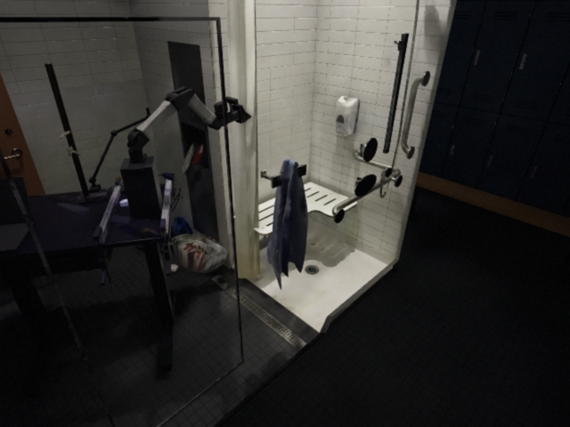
what is distance of the white plastic bag at (190, 256) to the camera
A) 2.68 metres
B) 1.47 metres
A) 2.68 metres
If I'm looking through this camera, how far away is the white shower curtain at (244, 134)?
A) 1.51 metres
B) 1.07 metres
C) 0.76 metres
D) 2.12 metres
D) 2.12 metres
Quick one: the blue grey towel at (290, 215) or point (193, 361), which is farther out from the camera?
A) the blue grey towel at (290, 215)
B) point (193, 361)
B) point (193, 361)
Depth estimate for point (256, 205), please.
A) 1.25 metres
B) 2.41 metres
C) 4.64 metres
B) 2.41 metres
How much further away from here is point (438, 374) than point (68, 124)?
A) 0.39 metres
B) 0.19 metres
A) 0.39 metres
